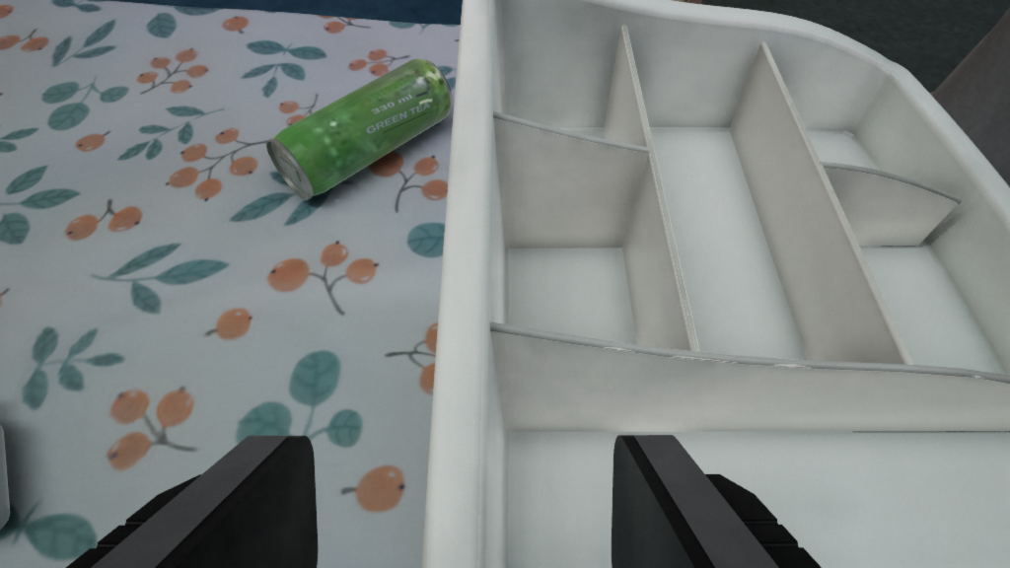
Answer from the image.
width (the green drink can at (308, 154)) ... 2.1 inches
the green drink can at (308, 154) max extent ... 6.1 inches
